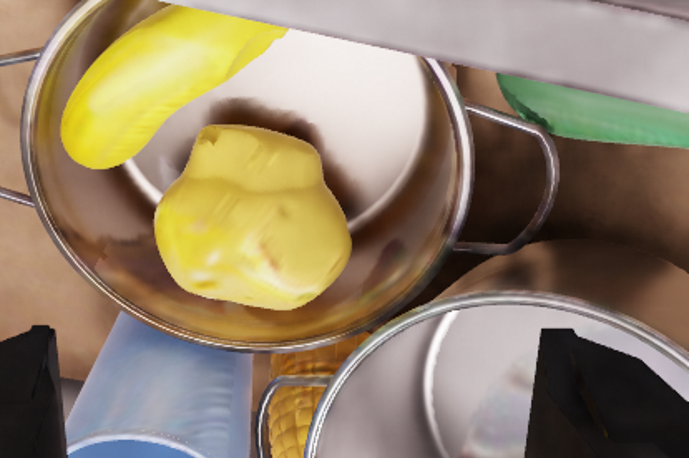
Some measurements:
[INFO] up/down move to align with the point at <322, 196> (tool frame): 18 millimeters down
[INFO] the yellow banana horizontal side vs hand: left
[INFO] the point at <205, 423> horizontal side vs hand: left
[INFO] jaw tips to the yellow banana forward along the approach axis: 104 millimeters
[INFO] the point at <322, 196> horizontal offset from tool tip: 9 millimeters to the right
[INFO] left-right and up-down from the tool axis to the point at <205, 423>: 17 millimeters to the left, then 60 millimeters down
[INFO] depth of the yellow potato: 216 millimeters
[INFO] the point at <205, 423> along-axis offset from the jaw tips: 89 millimeters
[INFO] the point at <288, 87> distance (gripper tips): 129 millimeters
